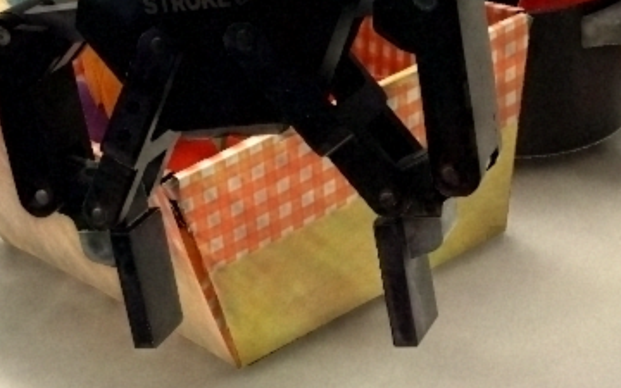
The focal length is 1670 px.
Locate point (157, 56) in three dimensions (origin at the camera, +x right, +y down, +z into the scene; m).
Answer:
(-0.041, -0.037, 0.446)

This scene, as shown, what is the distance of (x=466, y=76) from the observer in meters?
0.42

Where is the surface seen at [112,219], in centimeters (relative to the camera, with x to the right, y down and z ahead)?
(-5.6, 0.7, 47.4)

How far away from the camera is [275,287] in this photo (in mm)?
652

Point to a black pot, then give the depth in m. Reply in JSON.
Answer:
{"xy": [597, 92], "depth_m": 0.768}

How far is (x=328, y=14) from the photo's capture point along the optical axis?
0.43 m

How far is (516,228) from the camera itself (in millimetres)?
726

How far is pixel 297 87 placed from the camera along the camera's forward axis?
435mm

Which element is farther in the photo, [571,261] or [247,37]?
[571,261]

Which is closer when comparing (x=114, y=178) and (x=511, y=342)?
(x=114, y=178)

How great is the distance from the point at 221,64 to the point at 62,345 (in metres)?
0.30

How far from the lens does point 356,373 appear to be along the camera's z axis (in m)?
0.64

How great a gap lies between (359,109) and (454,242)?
26.6cm

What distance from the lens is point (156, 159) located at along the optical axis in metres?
0.49

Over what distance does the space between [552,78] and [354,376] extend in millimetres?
191

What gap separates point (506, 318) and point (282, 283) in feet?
0.29

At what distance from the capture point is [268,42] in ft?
1.42

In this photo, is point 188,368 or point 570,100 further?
point 570,100
